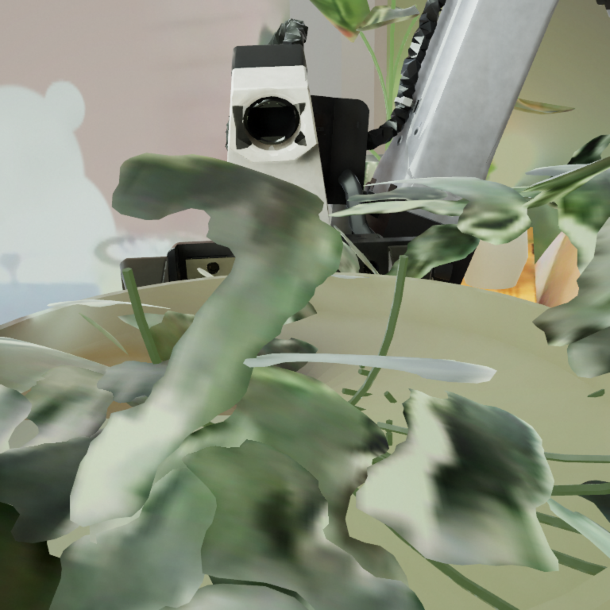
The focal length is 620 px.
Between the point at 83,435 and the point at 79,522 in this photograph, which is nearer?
the point at 79,522

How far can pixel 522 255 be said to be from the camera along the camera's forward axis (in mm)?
841

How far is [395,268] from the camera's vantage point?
209mm

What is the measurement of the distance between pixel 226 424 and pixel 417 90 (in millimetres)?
329

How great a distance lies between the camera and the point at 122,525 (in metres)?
0.06

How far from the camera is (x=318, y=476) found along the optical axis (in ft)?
0.25

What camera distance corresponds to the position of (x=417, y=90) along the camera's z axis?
1.195 feet

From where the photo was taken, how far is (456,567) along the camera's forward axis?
88mm

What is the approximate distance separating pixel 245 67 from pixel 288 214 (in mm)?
199

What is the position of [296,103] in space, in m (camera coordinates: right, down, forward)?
(-0.003, -0.075, 0.230)

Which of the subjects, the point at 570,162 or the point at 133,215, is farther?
the point at 570,162

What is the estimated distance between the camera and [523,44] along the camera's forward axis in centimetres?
34.4

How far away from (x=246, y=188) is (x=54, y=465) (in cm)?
3.8

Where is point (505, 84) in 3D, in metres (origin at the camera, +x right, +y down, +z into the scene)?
(0.113, -0.124, 0.348)

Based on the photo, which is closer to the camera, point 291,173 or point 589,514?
point 589,514

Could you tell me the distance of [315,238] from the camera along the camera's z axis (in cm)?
6.0

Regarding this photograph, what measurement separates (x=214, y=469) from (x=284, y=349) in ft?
0.34
